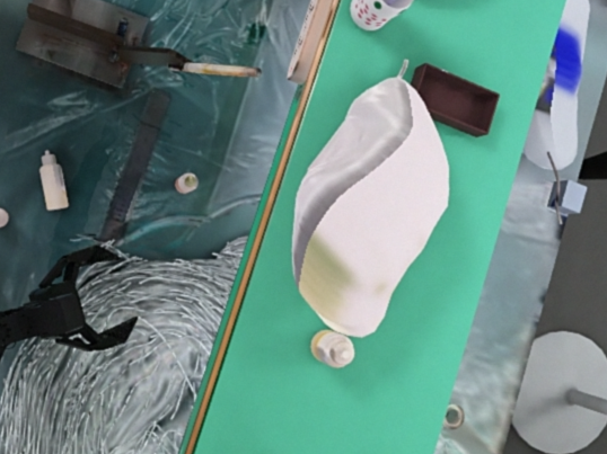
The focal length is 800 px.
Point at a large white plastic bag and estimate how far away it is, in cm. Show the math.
Location: (369, 243)
Edges: (310, 305), (425, 104)
Size in the image = sqrt((425 - 310)^2 + (305 - 104)^2) = 232 px
Physical size ≈ 29.9 cm
Distance = focal length * physical size / size in the image = 800 * 29.9 / 232 = 103.1 cm
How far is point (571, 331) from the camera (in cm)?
263.8
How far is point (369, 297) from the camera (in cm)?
95.3
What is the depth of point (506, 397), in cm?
173.7
